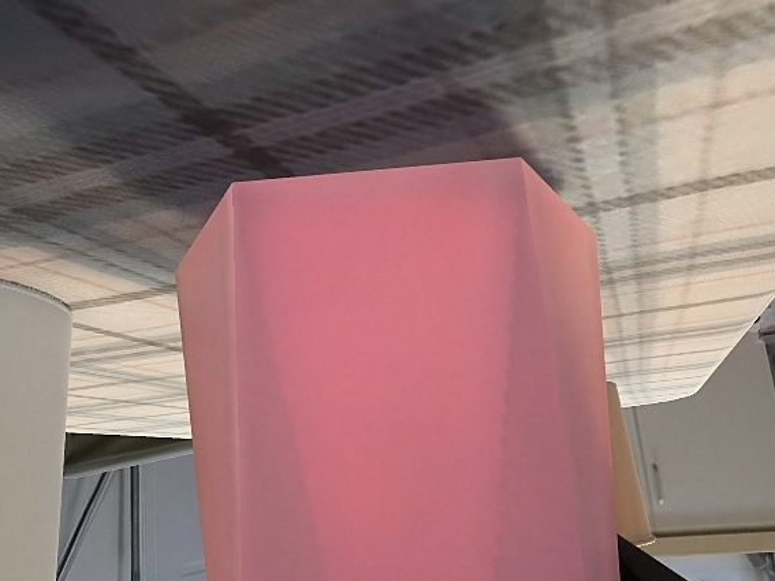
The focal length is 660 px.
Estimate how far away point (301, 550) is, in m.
0.08
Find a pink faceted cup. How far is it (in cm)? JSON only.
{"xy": [473, 368], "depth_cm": 7.9}
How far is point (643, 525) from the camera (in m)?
0.37
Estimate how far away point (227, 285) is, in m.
0.09
